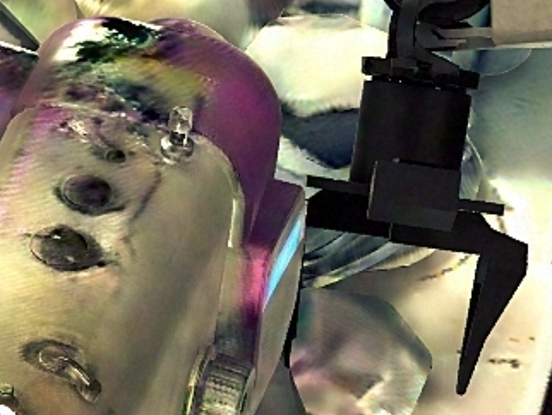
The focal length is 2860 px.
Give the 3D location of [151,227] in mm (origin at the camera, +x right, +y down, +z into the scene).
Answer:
(-55, 9, 1258)

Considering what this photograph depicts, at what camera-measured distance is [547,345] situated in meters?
1.558

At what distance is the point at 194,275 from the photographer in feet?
4.177

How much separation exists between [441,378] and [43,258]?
1.181ft

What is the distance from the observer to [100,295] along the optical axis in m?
1.217

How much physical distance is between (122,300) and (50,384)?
0.066m

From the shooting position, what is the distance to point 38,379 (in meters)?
1.170

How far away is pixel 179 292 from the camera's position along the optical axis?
1256 mm

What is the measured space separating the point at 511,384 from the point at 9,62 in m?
0.347

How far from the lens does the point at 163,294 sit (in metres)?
1.243

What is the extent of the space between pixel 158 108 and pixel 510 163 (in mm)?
401

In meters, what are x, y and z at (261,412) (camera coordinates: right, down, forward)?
(-0.008, 0.107, 1.491)

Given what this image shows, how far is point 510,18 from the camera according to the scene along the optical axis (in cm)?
144.3

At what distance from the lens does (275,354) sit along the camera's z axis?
142.4 cm

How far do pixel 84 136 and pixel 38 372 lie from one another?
0.524ft

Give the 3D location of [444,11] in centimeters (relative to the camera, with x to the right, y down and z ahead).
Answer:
(8.6, -10.0, 147.0)

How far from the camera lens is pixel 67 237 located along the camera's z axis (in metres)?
1.239

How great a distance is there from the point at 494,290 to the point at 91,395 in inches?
14.04
